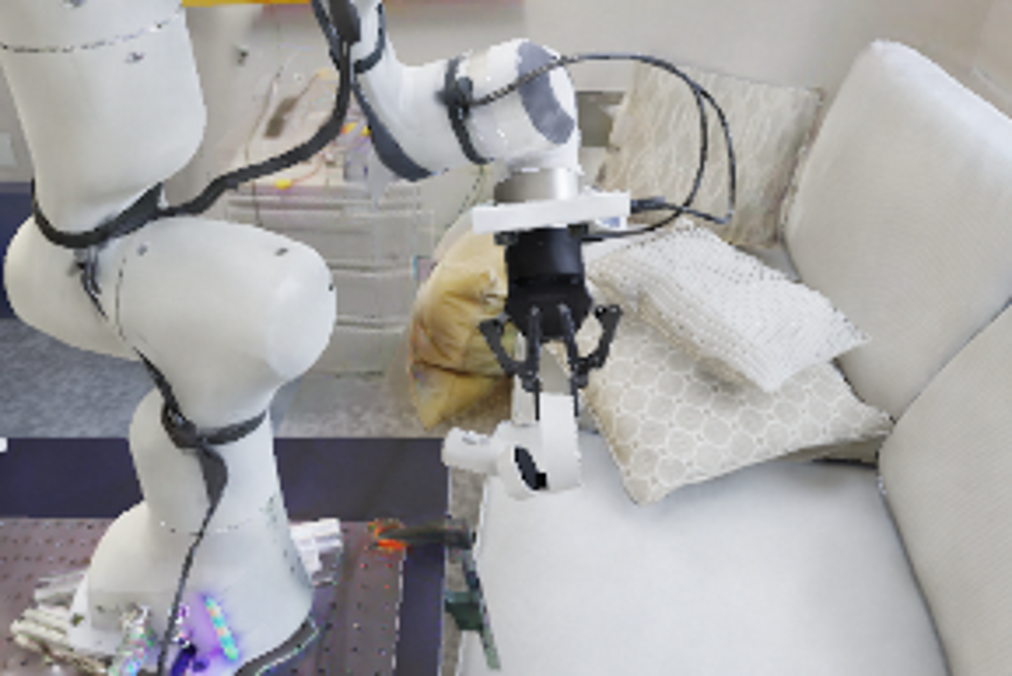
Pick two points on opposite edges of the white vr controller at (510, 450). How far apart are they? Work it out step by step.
Physical size ≈ 12.5 cm
Opposite edges: (445, 464), (577, 437)
Size in the image = √((577 - 445)² + (464 - 437)²) = 135 px
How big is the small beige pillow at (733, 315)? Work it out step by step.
Physical size ≈ 36.7 cm
Opposite edges: (616, 249), (820, 364)
Size in the image = √((820 - 616)² + (364 - 249)²) = 234 px
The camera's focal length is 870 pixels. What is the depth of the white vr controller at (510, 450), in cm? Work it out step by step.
Distance = focal length · physical size / size in the image = 870 · 12.5 / 135 = 80.6 cm
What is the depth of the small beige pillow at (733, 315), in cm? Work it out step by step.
Distance = focal length · physical size / size in the image = 870 · 36.7 / 234 = 136.4 cm
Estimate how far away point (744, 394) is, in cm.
140.1
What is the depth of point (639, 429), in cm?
139.1
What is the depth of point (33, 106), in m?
0.502
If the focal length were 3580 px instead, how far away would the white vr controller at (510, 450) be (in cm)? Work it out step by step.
Distance = focal length · physical size / size in the image = 3580 · 12.5 / 135 = 331.5 cm
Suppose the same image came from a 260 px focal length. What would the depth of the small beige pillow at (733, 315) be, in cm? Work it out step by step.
Distance = focal length · physical size / size in the image = 260 · 36.7 / 234 = 40.8 cm
